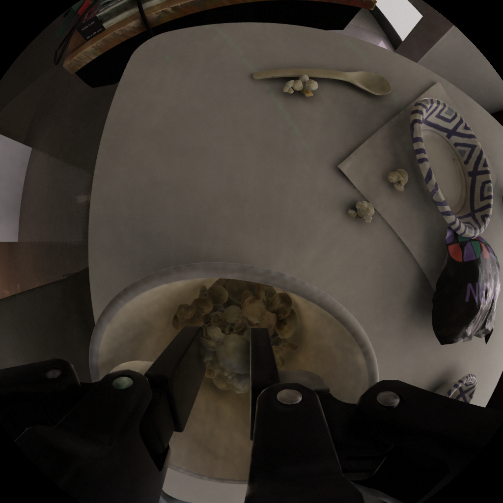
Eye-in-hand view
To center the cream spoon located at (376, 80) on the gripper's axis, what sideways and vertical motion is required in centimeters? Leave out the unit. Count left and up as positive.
(-14.6, 22.4)
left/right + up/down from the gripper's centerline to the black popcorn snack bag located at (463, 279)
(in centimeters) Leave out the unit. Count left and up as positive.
(-19.2, 1.4)
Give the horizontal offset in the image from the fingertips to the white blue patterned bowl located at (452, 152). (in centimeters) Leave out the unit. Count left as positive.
-25.5
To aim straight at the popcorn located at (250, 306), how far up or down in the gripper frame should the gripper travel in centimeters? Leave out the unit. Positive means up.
1.4
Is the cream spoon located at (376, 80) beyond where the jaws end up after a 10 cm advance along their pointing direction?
no
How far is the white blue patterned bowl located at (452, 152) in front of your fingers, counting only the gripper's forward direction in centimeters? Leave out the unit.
7.8
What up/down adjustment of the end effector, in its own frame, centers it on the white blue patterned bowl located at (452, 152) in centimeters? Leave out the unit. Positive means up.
15.8
